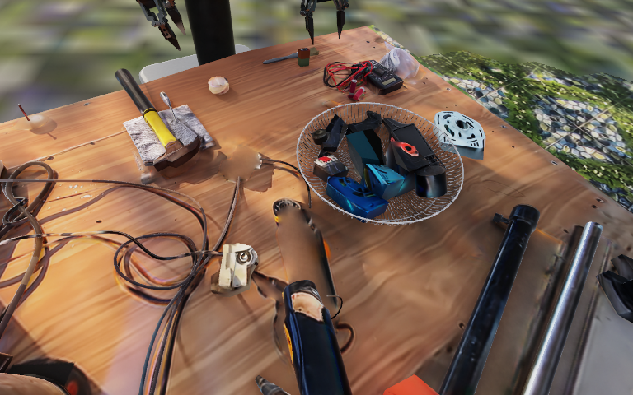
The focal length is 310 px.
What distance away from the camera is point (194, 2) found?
882mm

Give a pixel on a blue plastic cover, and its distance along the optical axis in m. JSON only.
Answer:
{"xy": [352, 202], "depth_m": 0.589}

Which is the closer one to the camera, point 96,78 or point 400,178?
point 400,178

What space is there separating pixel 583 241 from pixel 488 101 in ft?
4.34

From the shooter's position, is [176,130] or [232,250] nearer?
[232,250]

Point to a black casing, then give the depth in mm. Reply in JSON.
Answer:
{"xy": [408, 155], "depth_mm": 628}

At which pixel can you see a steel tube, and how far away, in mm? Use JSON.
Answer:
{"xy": [559, 334], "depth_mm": 495}

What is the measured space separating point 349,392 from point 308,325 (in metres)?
0.10

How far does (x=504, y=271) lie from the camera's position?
534 mm

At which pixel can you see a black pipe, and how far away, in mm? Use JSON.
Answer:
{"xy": [490, 309], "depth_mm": 493}

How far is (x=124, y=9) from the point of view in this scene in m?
2.00

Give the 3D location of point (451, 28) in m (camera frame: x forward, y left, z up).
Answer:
(2.163, -0.936, 1.176)

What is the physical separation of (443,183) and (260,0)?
2244 millimetres

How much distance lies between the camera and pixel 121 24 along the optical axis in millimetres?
1892

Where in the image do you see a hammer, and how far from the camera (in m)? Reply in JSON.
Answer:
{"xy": [177, 156], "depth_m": 0.635}

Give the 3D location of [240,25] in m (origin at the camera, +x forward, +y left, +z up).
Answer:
(1.996, 0.488, 1.101)

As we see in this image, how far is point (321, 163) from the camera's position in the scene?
0.66 metres

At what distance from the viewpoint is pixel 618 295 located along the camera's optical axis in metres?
0.56

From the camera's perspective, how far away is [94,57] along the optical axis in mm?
1690

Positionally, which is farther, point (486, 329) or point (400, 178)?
point (400, 178)

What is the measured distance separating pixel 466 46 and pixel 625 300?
193.7cm

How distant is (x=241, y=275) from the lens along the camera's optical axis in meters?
0.51
